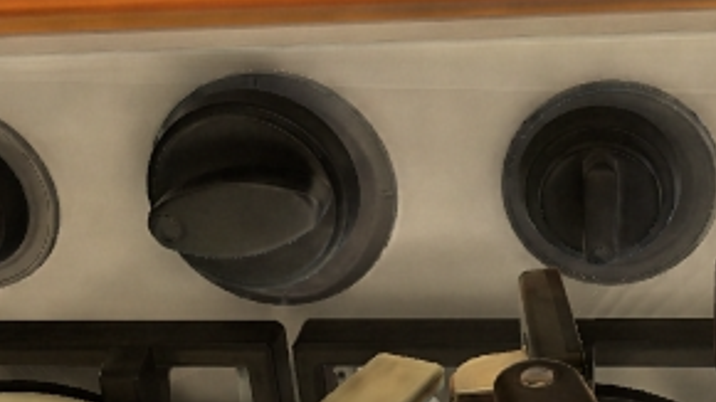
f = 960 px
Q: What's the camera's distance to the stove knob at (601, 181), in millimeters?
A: 198mm
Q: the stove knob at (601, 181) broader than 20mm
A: yep
